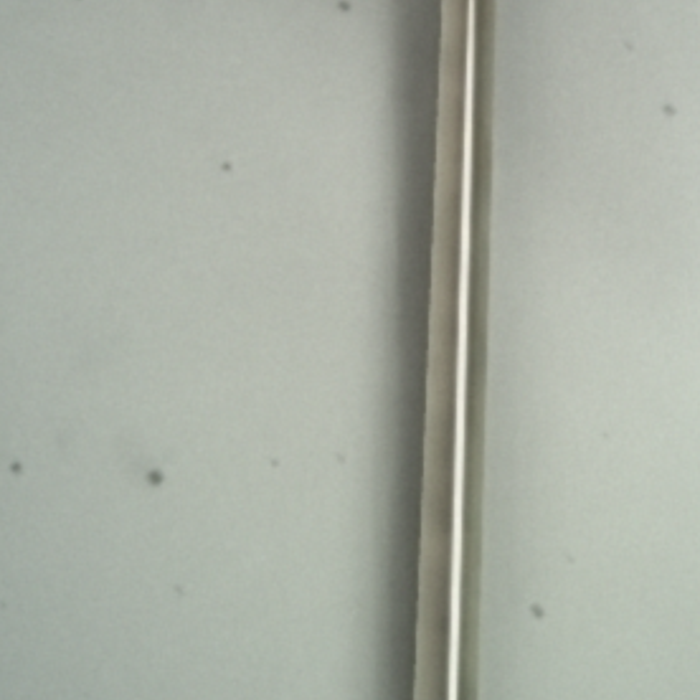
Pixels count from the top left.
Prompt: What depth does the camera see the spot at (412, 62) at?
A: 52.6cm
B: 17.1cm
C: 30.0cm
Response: B: 17.1cm

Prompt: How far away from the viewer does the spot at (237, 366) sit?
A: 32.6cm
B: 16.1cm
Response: B: 16.1cm

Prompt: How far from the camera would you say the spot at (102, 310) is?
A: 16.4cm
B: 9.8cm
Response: A: 16.4cm

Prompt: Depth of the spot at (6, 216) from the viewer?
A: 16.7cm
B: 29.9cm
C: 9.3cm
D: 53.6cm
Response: A: 16.7cm

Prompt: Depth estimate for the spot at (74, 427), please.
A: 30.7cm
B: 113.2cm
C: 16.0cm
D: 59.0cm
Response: C: 16.0cm

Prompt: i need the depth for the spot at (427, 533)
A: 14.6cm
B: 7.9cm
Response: A: 14.6cm

